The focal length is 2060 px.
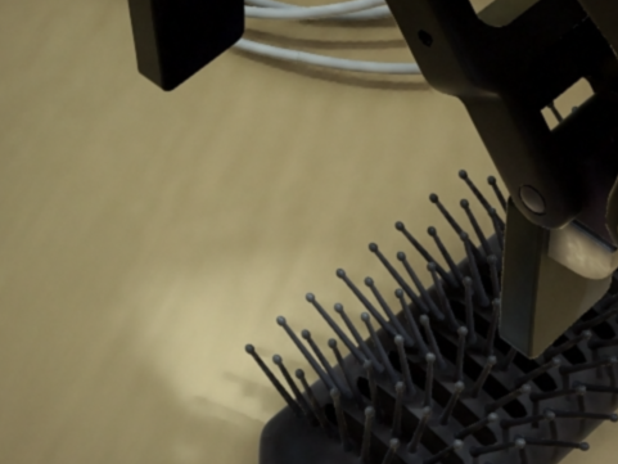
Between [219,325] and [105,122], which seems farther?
[105,122]

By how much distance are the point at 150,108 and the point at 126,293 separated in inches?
2.17

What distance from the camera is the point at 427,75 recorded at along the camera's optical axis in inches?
11.70

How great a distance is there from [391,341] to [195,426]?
1.80 inches

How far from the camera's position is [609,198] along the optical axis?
0.951 ft

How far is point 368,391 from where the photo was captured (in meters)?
0.411

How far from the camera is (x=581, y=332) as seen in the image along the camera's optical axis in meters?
0.415

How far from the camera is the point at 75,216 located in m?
0.463

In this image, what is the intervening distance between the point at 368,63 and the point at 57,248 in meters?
0.087

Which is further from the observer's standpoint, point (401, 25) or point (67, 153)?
point (67, 153)

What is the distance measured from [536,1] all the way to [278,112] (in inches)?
7.55

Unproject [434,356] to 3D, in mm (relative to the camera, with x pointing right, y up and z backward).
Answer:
(24, -23, -388)

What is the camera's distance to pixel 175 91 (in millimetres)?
488

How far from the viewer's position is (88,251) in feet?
1.499

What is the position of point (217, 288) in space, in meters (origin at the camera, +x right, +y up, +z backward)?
(-0.020, -0.012, -0.450)

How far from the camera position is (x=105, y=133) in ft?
1.573
